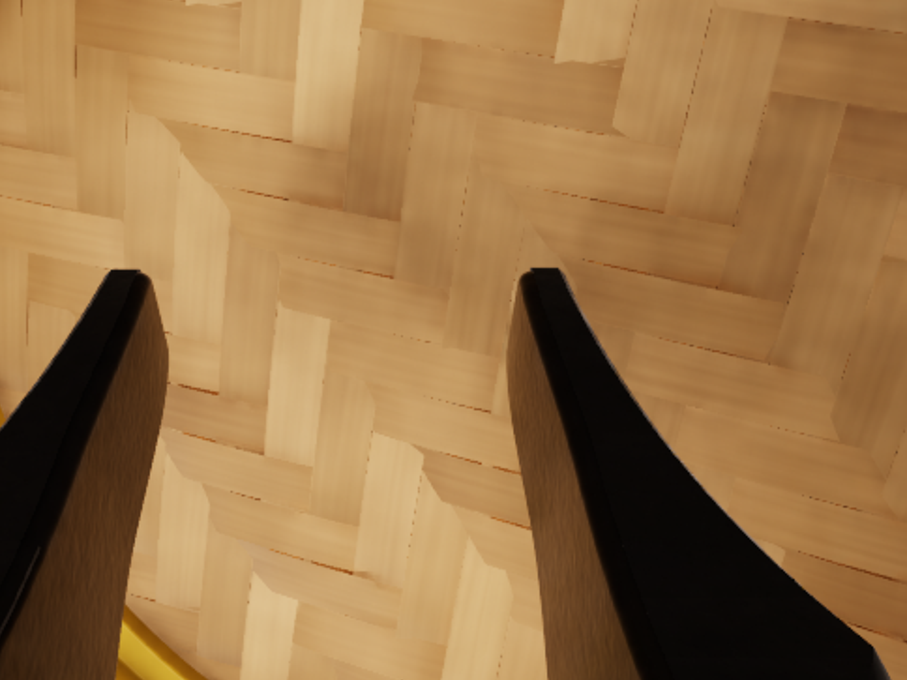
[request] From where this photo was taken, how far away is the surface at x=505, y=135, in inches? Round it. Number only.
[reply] 7
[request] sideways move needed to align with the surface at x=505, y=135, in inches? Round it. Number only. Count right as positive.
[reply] 1
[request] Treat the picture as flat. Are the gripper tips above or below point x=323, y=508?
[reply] above
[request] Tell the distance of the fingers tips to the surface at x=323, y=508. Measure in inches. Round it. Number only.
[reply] 3
